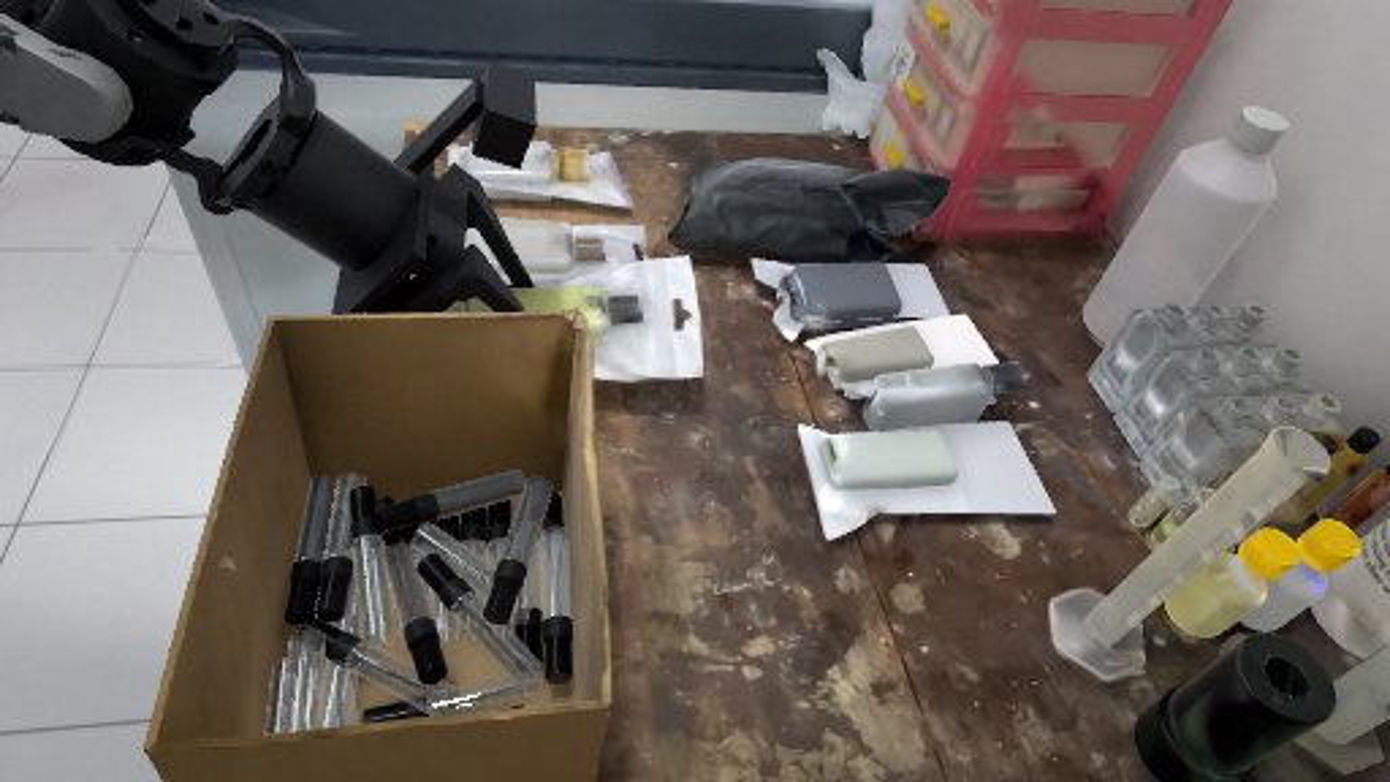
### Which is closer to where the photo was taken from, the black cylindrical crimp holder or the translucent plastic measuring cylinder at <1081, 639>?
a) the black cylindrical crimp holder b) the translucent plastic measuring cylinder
a

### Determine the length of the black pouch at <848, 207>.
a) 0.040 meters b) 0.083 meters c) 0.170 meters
c

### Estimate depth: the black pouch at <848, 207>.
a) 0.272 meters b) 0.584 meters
b

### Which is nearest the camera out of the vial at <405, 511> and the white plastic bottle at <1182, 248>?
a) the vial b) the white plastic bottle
a

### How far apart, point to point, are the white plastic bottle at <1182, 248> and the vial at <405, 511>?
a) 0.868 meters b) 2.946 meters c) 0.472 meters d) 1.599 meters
c

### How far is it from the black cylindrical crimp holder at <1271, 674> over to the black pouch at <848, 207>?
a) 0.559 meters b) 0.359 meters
b

